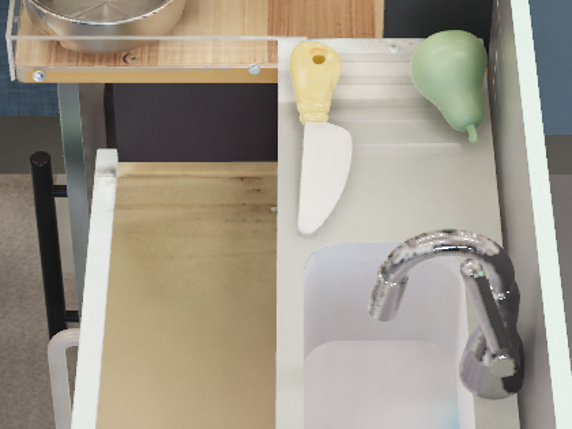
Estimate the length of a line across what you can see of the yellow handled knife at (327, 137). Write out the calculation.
Physical size ≈ 2.4 cm
Opposite edges: (303, 139), (351, 136)
Size in pixels = √((351 - 303)² + (139 - 136)²) = 48 px
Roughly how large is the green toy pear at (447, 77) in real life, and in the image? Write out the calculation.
Physical size ≈ 4.6 cm
Opposite edges: (445, 119), (450, 29)
Size in pixels = √((450 - 445)² + (119 - 29)²) = 90 px
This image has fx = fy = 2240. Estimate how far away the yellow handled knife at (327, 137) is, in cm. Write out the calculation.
Depth = focal length · physical size / size in pixels = 2240 · 2.4 / 48 = 112.0 cm
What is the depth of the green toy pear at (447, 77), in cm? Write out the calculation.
Depth = focal length · physical size / size in pixels = 2240 · 4.6 / 90 = 114.5 cm
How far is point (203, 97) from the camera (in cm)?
123.5
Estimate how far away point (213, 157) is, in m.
1.267
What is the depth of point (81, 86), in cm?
125.2
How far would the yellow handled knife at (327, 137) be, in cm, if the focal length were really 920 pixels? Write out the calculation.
Depth = focal length · physical size / size in pixels = 920 · 2.4 / 48 = 46.0 cm
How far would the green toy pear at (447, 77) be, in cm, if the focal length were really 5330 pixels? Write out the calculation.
Depth = focal length · physical size / size in pixels = 5330 · 4.6 / 90 = 272.4 cm
